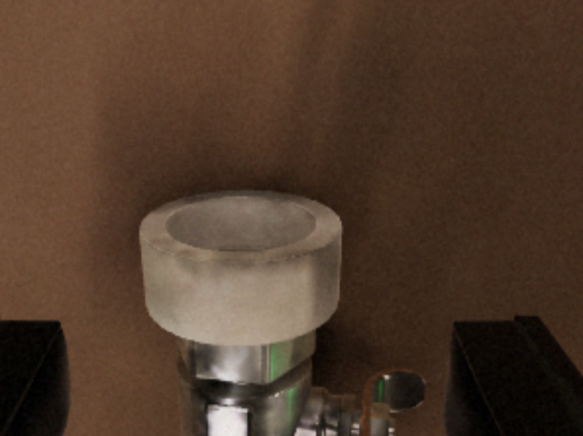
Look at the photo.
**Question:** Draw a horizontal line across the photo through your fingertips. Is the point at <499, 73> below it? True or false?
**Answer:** False.

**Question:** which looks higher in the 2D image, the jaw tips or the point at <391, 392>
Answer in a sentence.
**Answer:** The jaw tips are higher in the 2D image.

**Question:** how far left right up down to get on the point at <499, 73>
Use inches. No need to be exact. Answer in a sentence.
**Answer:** The alignment correction needed for the point at <499, 73> in the end effector's frame is 2 inches to the right and 2 inches up.

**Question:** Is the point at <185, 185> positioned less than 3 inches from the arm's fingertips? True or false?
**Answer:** True.

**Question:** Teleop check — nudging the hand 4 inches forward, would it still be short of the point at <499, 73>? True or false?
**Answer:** False.

